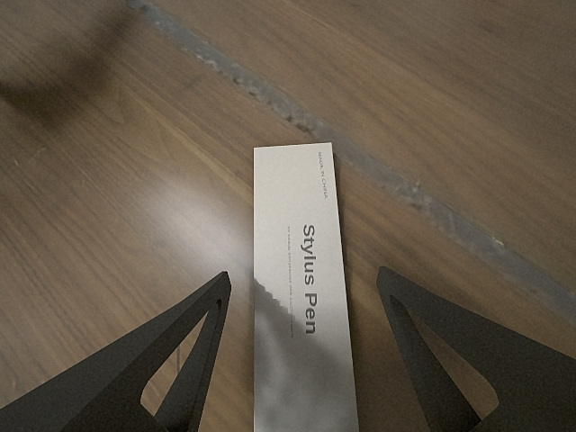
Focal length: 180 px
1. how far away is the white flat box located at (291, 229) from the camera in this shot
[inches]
4.8 in.
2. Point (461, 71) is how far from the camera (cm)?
15.7 cm.
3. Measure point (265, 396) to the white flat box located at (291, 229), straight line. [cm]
9.7 cm.
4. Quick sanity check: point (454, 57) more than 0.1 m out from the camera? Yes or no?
Yes.
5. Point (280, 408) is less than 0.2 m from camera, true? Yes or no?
Yes.
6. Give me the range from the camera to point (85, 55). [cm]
18.5 cm.
